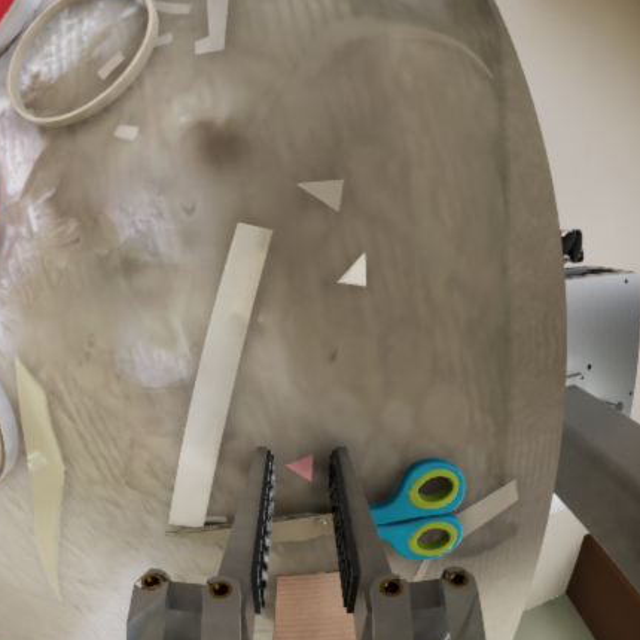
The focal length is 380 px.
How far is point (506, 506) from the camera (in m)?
0.175
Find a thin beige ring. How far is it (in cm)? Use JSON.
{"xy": [15, 60], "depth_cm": 10.0}
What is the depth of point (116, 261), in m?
0.141
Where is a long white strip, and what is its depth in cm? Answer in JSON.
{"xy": [195, 485], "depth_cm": 16.8}
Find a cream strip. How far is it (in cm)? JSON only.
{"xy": [48, 515], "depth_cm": 18.1}
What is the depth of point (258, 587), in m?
0.094
